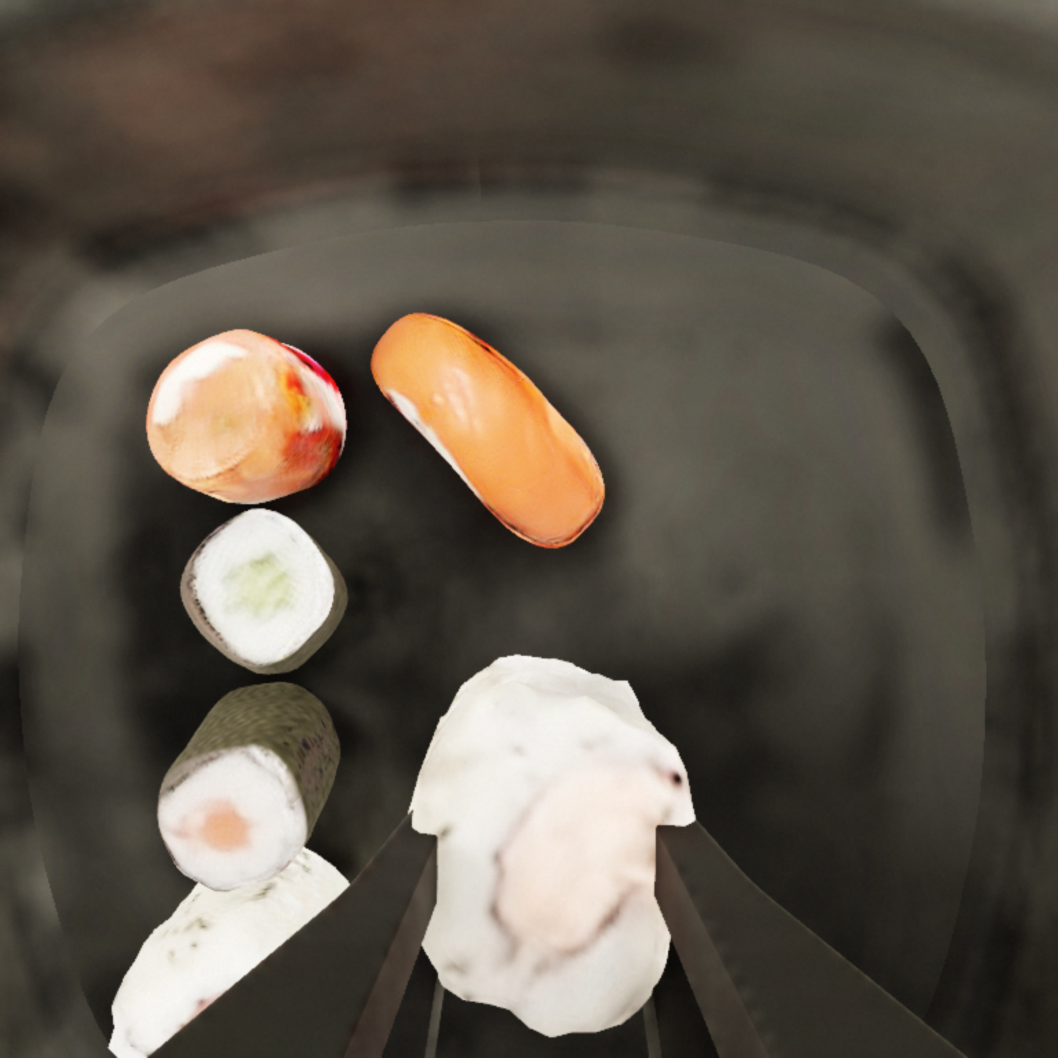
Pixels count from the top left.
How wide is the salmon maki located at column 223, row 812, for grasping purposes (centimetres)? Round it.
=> Roughly 3 centimetres.
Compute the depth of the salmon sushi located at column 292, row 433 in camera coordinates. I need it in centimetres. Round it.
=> Roughly 15 centimetres.
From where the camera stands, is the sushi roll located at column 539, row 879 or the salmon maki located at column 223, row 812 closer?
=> The sushi roll.
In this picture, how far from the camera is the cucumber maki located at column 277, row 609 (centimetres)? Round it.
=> Roughly 14 centimetres.
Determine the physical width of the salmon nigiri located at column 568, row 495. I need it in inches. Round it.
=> Roughly 1 inch.
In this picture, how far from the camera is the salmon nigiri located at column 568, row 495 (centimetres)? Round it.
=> Roughly 15 centimetres.
